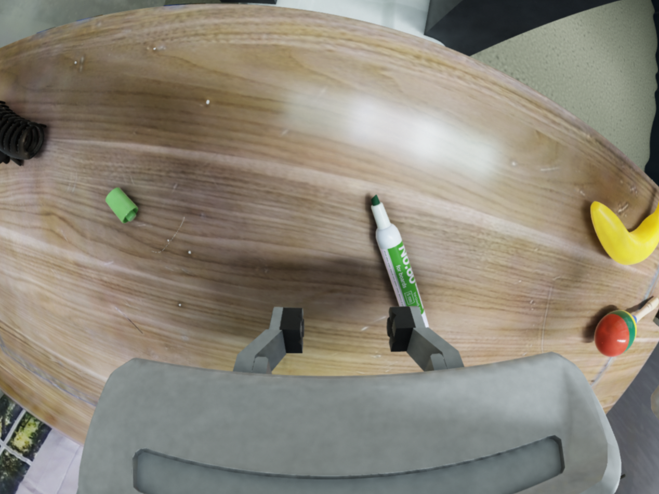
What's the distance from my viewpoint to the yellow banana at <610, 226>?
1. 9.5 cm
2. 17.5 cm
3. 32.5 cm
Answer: 2
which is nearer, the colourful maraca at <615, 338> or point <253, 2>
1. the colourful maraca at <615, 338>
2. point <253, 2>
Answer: 1
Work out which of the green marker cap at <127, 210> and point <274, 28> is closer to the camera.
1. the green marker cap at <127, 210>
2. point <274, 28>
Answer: 2
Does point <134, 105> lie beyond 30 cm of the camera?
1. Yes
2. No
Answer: 2
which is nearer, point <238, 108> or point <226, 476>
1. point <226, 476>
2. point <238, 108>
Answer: 1
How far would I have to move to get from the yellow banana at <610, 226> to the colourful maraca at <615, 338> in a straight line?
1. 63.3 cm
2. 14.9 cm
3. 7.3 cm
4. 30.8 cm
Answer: 2
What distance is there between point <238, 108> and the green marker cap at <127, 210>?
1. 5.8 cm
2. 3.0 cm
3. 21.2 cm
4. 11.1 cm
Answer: 4
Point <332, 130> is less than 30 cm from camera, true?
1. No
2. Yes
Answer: 2
